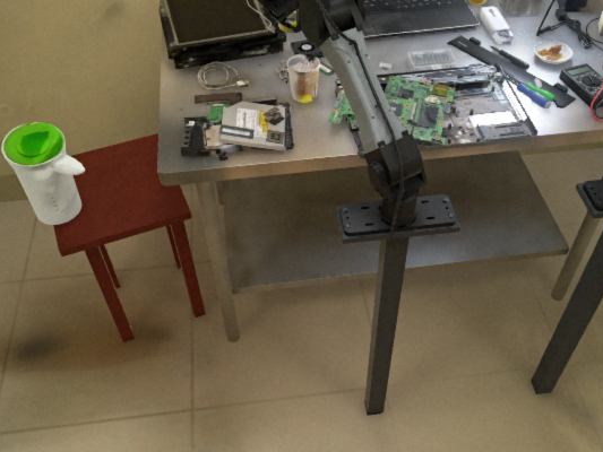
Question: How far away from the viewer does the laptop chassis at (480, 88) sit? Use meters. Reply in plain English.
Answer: That's 1.41 m.

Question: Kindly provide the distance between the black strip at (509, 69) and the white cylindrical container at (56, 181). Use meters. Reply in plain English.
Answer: 1.02 m or so.

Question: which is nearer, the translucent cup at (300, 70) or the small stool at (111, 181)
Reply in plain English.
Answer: The translucent cup is nearer.

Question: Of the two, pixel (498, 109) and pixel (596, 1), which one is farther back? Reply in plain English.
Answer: Pixel (596, 1) is deeper.

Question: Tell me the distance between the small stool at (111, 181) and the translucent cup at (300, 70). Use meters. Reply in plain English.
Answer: Best guess: 0.56 m.

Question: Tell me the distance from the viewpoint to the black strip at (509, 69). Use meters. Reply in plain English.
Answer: I'd estimate 1.45 m.

